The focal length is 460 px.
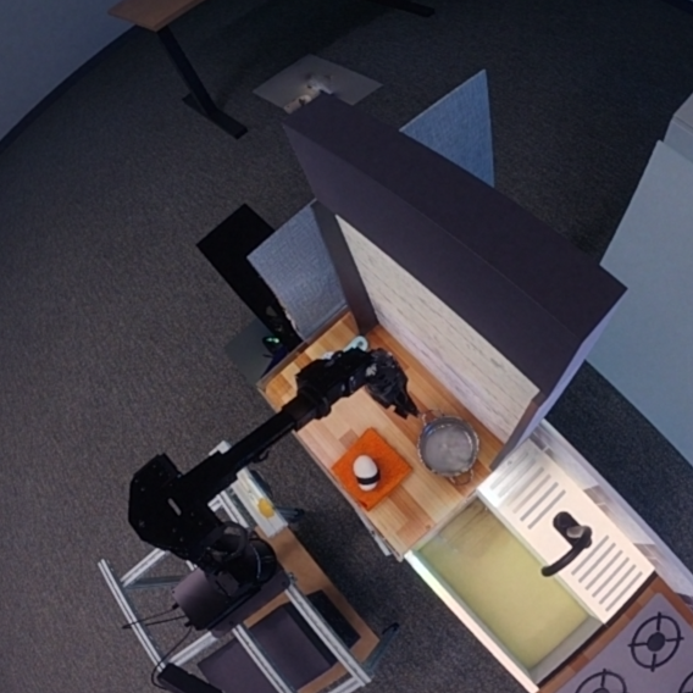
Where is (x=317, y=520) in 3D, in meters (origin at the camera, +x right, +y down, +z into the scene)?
(-0.080, 0.491, 1.229)

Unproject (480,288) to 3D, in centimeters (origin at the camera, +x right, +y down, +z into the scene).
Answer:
(10.2, -4.4, 33.9)

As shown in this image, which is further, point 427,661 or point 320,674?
point 427,661

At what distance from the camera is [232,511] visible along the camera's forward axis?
2.538 ft

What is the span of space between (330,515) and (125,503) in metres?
0.737

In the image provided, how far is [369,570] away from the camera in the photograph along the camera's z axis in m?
1.142

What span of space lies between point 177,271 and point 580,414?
151.9cm

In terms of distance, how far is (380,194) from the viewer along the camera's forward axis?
14.28 inches

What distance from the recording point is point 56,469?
1.509 m

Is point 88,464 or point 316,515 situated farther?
point 88,464

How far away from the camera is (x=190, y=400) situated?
1.476 m

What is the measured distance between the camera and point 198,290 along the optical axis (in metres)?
1.650

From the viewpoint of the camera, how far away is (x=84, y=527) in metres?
1.385

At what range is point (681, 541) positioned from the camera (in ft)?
3.115

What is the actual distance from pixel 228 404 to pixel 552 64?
205.6 cm

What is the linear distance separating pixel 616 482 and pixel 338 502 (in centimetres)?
78.6

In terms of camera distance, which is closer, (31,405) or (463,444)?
(463,444)

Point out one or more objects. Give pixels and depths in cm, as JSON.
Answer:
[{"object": "silver metal pot", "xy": [441, 444], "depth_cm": 72.1}]
